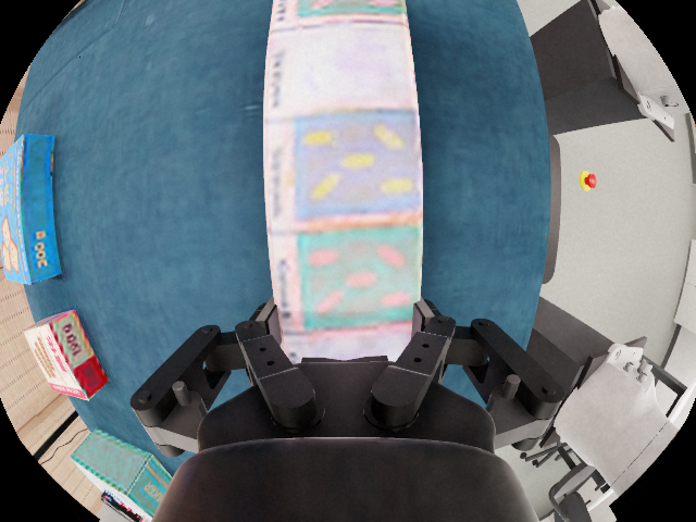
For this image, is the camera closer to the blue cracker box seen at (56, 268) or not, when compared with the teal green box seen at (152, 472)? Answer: yes
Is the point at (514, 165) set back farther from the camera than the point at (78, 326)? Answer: no
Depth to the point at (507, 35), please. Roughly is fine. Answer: 13 cm
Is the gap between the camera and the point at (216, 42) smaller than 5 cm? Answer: no
